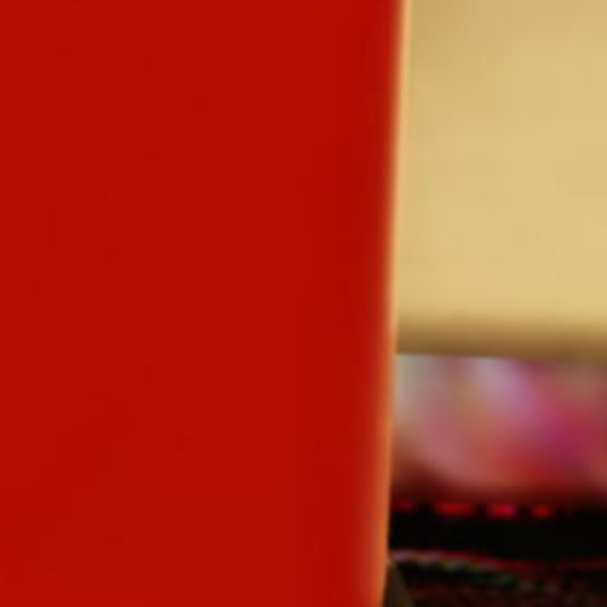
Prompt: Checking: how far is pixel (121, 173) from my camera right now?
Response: About 6.2cm.

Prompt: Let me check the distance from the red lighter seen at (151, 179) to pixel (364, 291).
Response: About 1.1cm.

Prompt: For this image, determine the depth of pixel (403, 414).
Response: About 14.1cm.

